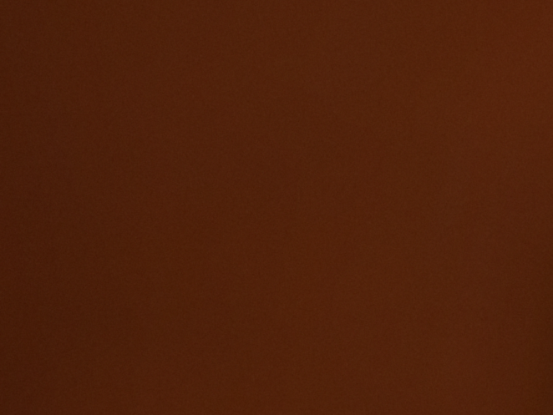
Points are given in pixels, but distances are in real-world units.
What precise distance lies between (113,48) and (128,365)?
0.209 metres

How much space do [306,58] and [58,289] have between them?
7.82 inches

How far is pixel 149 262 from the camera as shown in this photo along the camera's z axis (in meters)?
1.188

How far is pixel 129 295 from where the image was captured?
119.6cm

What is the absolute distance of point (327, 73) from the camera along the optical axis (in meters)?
1.150

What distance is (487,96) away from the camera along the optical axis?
1.178 metres

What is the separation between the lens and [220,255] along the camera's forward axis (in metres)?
1.195

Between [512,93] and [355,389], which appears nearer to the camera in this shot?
[512,93]

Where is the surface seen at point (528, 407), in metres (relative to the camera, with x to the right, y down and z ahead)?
(0.158, 0.126, 1.294)

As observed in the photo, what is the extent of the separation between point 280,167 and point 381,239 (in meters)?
0.082

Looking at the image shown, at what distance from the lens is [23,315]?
3.898ft

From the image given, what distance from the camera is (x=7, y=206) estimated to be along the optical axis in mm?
1151

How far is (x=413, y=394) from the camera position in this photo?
127.1cm

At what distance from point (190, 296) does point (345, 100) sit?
0.496ft

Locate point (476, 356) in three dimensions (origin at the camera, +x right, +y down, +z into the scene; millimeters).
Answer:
(123, 92, 1266)

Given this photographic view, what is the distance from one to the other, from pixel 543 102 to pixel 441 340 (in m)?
0.166

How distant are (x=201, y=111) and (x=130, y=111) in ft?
0.132

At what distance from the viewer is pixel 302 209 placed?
119.0cm

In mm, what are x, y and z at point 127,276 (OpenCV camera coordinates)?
(-87, 40, 1189)

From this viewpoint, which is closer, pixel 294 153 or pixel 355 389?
pixel 294 153
